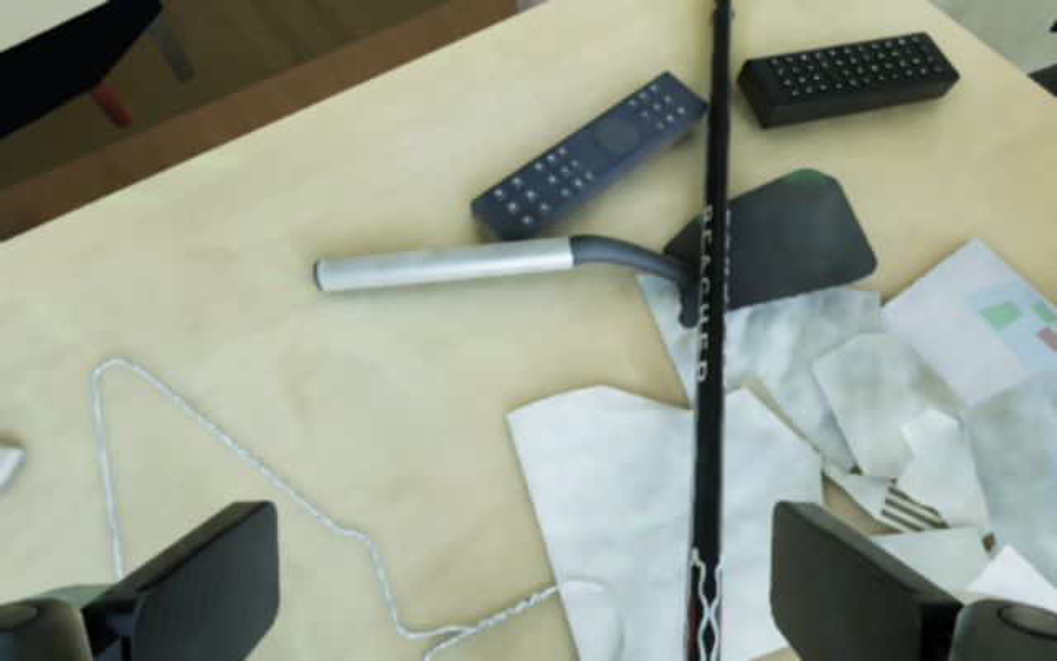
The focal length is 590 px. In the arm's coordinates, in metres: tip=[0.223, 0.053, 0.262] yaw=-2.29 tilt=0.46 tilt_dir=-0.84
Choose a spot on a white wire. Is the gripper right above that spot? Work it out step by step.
White wire: pixel (527, 602)
Going straight down, the gripper lands at: (502, 570)
Error right in the picture ≈ 0.014 m
Error up in the picture ≈ -0.016 m
Picture right, in the arm's axes = (cos(yaw), sin(yaw)) = (cos(-2.29), sin(-2.29)) = (-0.659, -0.752)
Picture up, in the arm's axes = (-sin(yaw), cos(yaw)) = (0.752, -0.659)
Move = error right × picture right + error up × picture up = 0.014 × (-0.659, -0.752) + (-0.016) × (0.752, -0.659) = (-0.021, 0.000) m
New position = tip + move = (0.223, 0.053) + (-0.021, 0.000) = (0.202, 0.053) m
Distance to move = √((-0.021)² + 0.000²) = 0.021 m
Lined up (within 0.02 m)? 0.021 ≥ 0.02, so no
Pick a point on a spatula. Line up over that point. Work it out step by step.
Spatula: pixel (816, 243)
Going straight down, the gripper lands at: (502, 570)
Error right in the picture ≈ 0.195 m
Error up in the picture ≈ 0.190 m
Picture right, in the arm's axes = (cos(yaw), sin(yaw)) = (cos(-2.29), sin(-2.29)) = (-0.659, -0.752)
Picture up, in the arm's axes = (-sin(yaw), cos(yaw)) = (0.752, -0.659)
Move = error right × picture right + error up × picture up = 0.195 × (-0.659, -0.752) + 0.190 × (0.752, -0.659) = (0.014, -0.272) m
New position = tip + move = (0.223, 0.053) + (0.014, -0.272) = (0.237, -0.219) m
Distance to move = √(0.014² + (-0.272)²) = 0.272 m
Lined up to begin with (within 0.02 m)? 0.272 ≥ 0.02, so no
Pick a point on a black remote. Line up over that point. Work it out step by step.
Black remote: pixel (529, 205)
Going straight down, the gripper lands at: (502, 570)
Error right in the picture ≈ 0.013 m
Error up in the picture ≈ 0.220 m
Picture right, in the arm's axes = (cos(yaw), sin(yaw)) = (cos(-2.29), sin(-2.29)) = (-0.659, -0.752)
Picture up, in the arm's axes = (-sin(yaw), cos(yaw)) = (0.752, -0.659)
Move = error right × picture right + error up × picture up = 0.013 × (-0.659, -0.752) + 0.220 × (0.752, -0.659) = (0.157, -0.155) m
New position = tip + move = (0.223, 0.053) + (0.157, -0.155) = (0.380, -0.102) m
Distance to move = √(0.157² + (-0.155)²) = 0.221 m
Lined up to begin with (within 0.02 m)? 0.221 ≥ 0.02, so no
